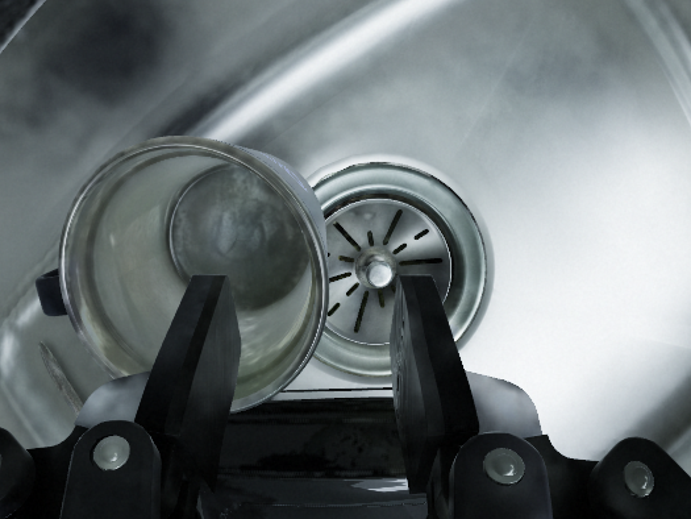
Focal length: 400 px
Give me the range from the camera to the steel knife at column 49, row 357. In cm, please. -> Approximately 21.9 cm
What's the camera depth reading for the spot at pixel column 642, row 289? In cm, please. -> Approximately 20.3 cm
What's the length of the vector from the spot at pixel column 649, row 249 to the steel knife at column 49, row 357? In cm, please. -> Approximately 40.1 cm
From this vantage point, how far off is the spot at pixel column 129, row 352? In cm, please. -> Approximately 12.9 cm
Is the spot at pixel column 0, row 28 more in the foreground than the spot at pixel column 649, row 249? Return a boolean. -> True
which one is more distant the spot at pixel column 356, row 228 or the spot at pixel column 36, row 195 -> The spot at pixel column 356, row 228
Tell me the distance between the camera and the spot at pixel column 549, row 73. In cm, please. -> Approximately 18.8 cm
